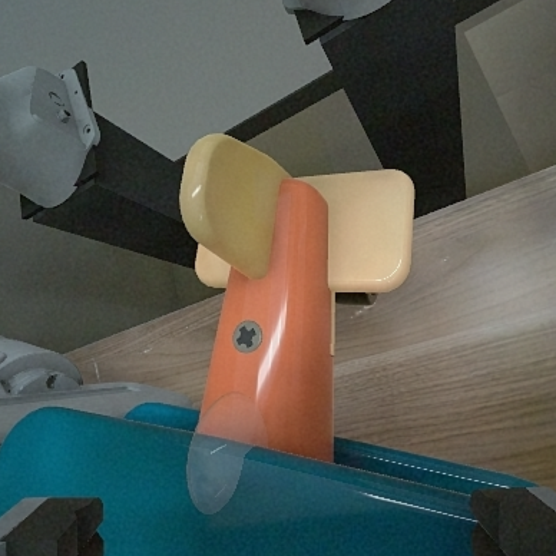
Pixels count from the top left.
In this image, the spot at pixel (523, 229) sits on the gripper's right.
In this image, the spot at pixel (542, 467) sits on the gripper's right.
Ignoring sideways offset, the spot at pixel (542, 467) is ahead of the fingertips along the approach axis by 21.1 centimeters.
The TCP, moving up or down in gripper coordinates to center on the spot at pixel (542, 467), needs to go 8.3 centimeters down.
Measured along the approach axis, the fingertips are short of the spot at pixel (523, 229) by 23.8 centimeters.
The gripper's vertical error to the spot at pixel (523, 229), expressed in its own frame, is 9.9 centimeters up.
